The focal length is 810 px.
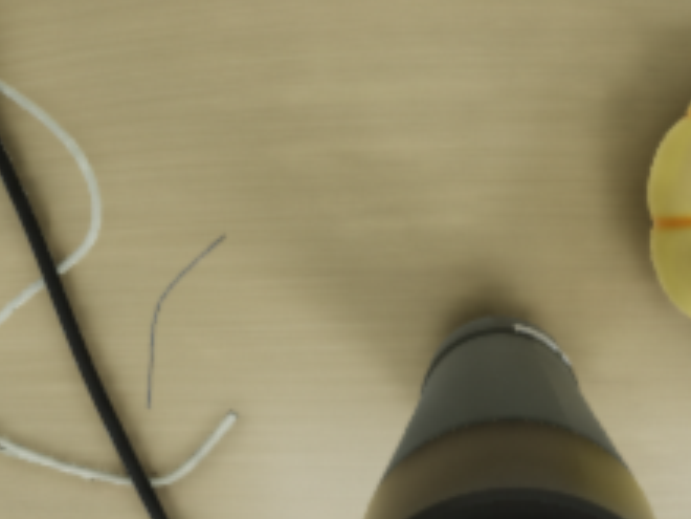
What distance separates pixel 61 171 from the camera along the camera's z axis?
382mm

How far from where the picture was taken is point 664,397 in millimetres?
339

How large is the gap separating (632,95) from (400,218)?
115 millimetres

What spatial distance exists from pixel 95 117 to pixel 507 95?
0.631 feet

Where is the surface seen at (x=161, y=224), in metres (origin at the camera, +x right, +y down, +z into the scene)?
(-0.086, -0.017, 0.374)

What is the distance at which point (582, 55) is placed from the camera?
33.7 centimetres

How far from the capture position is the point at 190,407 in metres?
0.378

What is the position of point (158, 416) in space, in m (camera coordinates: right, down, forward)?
(-0.092, 0.073, 0.381)

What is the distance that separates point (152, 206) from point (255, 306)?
69 mm

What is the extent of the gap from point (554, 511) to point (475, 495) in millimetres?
13

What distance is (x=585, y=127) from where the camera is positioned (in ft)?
1.110

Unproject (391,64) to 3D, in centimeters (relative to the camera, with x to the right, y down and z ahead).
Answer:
(1.8, -8.6, 35.1)

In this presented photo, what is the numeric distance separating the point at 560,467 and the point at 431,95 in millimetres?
236

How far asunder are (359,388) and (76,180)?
6.66 inches

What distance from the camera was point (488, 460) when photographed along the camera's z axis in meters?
0.144

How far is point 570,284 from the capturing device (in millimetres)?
344

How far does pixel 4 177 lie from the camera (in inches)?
14.74

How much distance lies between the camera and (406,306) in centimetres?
35.7
